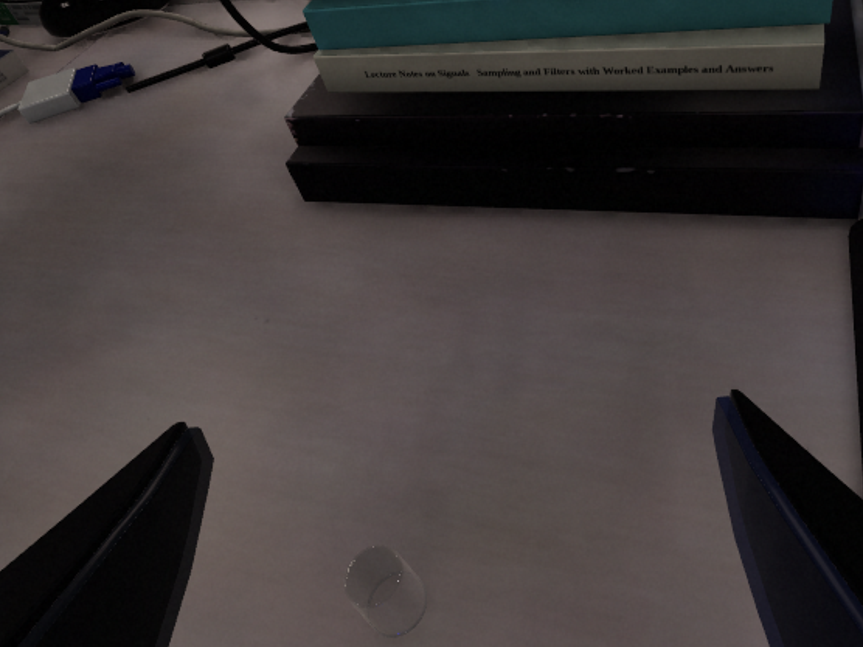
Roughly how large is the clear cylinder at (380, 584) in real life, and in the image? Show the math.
Actual size ≈ 3.1 cm
Opposite edges: (355, 555), (415, 626)
Size in pixels = √((415 - 355)² + (626 - 555)²) = 93 px
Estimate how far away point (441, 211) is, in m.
0.385
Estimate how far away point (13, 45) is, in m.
0.655
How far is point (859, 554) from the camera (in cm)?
7.9
